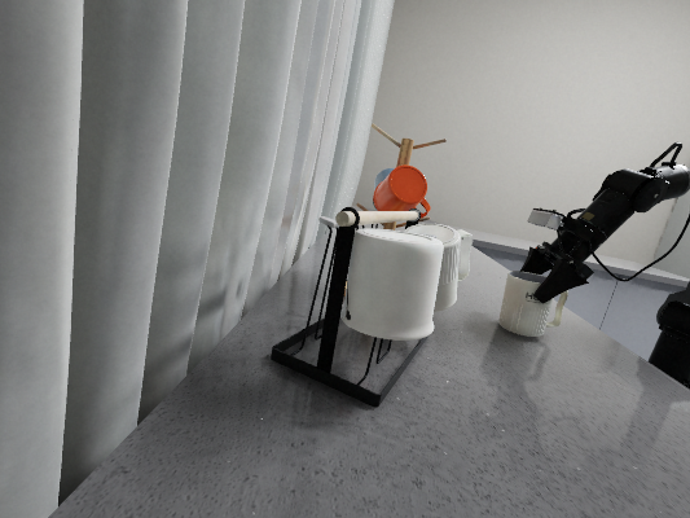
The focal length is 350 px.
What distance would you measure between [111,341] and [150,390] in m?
0.12

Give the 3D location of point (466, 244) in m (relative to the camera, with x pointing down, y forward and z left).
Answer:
(-0.021, 0.482, -0.172)

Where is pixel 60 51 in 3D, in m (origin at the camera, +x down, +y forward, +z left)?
(-0.076, 0.132, 0.104)

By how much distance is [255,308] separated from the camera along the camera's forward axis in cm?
51.0

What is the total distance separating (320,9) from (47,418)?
0.56 m

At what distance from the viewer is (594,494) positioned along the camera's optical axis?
0.899 feet

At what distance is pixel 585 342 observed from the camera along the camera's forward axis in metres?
0.62

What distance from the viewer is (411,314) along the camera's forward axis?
0.31 metres

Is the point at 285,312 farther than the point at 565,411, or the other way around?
the point at 285,312

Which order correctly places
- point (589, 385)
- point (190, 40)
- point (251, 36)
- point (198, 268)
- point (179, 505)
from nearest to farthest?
1. point (179, 505)
2. point (190, 40)
3. point (198, 268)
4. point (251, 36)
5. point (589, 385)

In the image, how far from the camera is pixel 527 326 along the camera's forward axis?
22.78 inches

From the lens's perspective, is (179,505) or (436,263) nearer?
(179,505)

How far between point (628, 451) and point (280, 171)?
1.729 ft

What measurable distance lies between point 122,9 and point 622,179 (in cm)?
66.2

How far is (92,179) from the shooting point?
0.19 meters

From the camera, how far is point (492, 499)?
254 mm

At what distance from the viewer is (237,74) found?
354 mm
